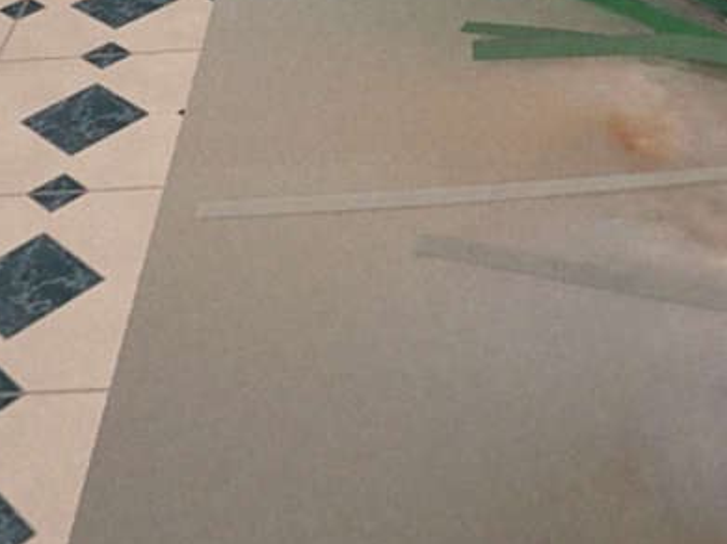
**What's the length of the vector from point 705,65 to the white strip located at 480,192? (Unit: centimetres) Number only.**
12.0

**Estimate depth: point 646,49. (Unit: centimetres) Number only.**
46.5

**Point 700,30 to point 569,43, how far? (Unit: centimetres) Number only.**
5.6

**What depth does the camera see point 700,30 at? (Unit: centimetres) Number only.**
47.0

